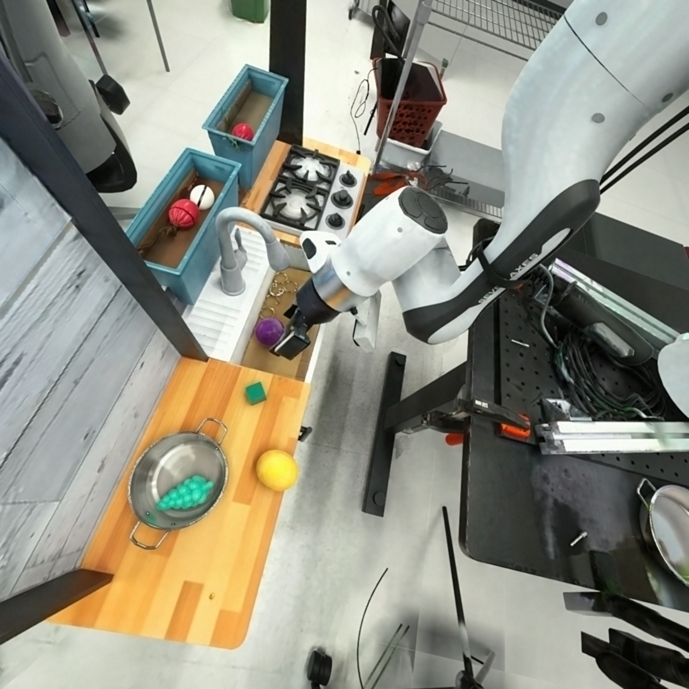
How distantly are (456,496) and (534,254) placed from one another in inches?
42.47

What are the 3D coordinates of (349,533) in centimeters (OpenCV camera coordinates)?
(1.5, 63.1, 100.6)

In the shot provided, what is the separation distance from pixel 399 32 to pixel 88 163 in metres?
1.324

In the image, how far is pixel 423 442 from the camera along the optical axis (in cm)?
118.0

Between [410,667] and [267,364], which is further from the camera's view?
[410,667]

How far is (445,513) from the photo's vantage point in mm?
1051

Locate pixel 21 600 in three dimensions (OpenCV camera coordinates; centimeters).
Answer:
(-33.7, 26.7, 31.4)

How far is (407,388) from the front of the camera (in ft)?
4.121

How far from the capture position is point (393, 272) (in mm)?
375

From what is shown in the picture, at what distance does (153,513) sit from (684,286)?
6.177 feet

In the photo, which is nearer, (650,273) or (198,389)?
(198,389)

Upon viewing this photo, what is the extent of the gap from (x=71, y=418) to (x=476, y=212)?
2029 millimetres

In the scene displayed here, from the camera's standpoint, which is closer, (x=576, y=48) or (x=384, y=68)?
(x=576, y=48)

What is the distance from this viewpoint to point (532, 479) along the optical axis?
1.376ft

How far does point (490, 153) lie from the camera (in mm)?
1657

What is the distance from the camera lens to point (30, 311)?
253 millimetres

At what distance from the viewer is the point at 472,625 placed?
0.972 metres
